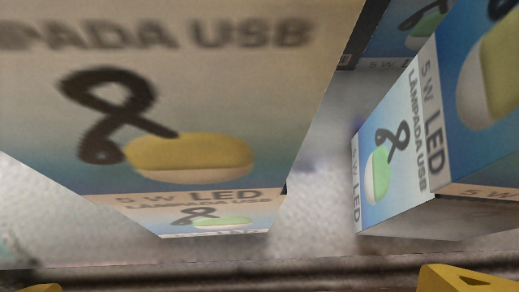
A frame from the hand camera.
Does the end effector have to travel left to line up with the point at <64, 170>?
Yes.
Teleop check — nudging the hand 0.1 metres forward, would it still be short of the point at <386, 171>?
No.
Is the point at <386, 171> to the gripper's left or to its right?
Right.
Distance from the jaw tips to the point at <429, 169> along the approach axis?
~0.040 metres.
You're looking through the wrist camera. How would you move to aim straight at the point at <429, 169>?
Right 0.064 metres, then up 0.010 metres.
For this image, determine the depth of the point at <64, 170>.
~0.085 metres.
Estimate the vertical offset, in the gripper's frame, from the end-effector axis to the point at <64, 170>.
Up 0.030 metres.
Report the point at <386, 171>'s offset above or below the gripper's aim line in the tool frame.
Down 0.013 metres.
